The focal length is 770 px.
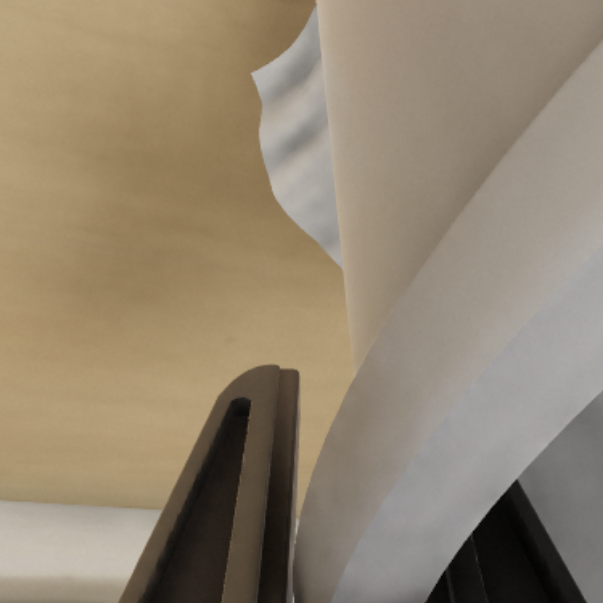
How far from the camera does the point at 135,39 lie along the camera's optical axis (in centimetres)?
32.4

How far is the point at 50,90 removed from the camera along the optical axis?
13.23 inches

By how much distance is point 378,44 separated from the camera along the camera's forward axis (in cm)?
10.3

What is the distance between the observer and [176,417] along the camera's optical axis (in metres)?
0.525

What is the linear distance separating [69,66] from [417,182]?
0.943 ft

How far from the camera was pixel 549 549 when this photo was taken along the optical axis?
7.6cm

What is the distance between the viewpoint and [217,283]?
43.7 cm

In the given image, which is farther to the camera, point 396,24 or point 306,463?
point 306,463

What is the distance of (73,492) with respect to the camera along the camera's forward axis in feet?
1.890

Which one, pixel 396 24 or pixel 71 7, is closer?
pixel 396 24

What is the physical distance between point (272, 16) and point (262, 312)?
18.6 centimetres

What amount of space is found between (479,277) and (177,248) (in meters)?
0.379

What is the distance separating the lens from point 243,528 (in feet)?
0.258

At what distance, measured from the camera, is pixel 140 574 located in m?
0.074

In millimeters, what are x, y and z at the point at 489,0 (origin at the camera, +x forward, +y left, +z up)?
(72, -18, 29)

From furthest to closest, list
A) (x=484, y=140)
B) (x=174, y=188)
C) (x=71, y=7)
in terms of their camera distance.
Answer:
(x=174, y=188), (x=71, y=7), (x=484, y=140)

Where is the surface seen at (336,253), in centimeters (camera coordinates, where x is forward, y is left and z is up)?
(19.8, -0.9, 1.2)

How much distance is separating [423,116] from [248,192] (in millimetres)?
316

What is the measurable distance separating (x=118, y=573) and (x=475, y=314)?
572 millimetres

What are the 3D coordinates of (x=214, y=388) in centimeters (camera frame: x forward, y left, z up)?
(50.7, 5.6, -5.6)

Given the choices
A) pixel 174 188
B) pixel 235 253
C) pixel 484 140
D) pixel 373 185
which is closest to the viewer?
pixel 484 140

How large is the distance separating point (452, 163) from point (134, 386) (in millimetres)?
445

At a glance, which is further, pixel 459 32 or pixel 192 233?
pixel 192 233
